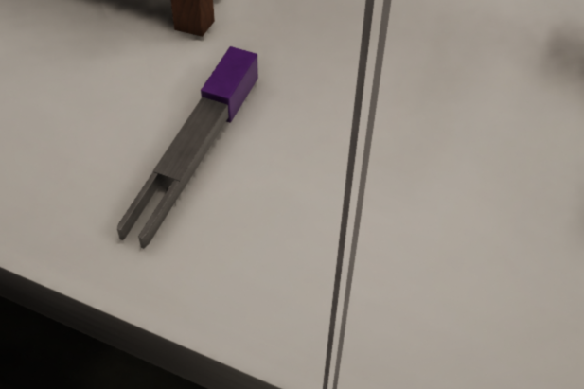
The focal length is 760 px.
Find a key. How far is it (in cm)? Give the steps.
Location: (241, 73)
Edges: (174, 138), (204, 156)
Apparent size = √((204 - 174)² + (156 - 138)²) = 35 px
Actual size ≈ 1.4 cm
Distance = focal length × actual size / apparent size = 760 × 1.4 / 35 = 30.4 cm
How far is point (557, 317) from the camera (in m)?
0.267
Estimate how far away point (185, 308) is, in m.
0.274
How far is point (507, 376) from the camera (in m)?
0.252
